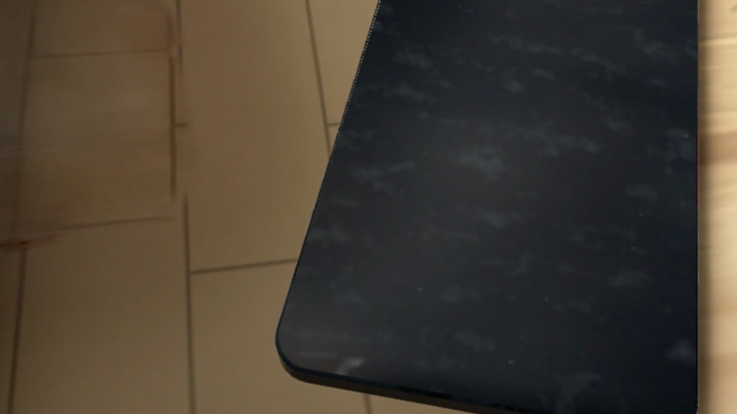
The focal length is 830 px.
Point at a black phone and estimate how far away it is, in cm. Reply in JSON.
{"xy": [469, 197], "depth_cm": 16.1}
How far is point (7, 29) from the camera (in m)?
1.28
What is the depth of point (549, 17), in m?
0.19
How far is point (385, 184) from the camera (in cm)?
16.1
